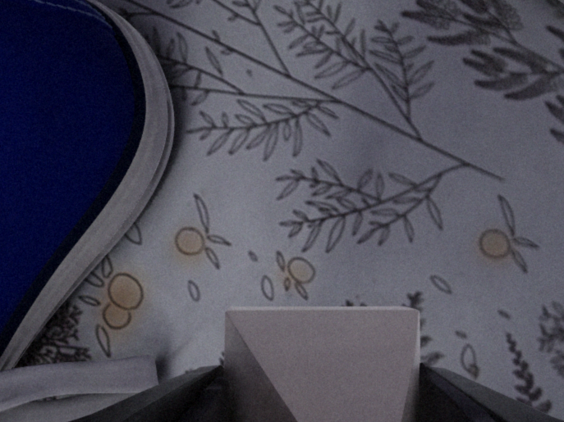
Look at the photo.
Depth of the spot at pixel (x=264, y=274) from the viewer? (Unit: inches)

7.1 in

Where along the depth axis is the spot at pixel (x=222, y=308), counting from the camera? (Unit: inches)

7.2 in

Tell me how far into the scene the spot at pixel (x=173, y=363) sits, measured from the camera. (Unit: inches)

7.2 in

